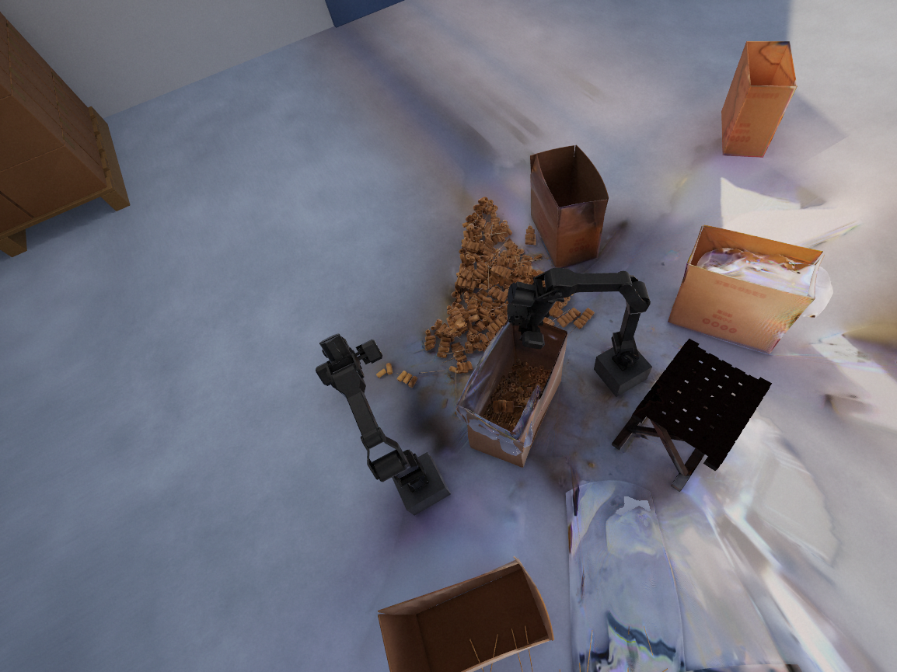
real length of the open brown cardboard box at [434, 648] (metres) = 0.40
farther one between the liner bag at [479, 388] and the dark stand at [719, 436] = liner bag
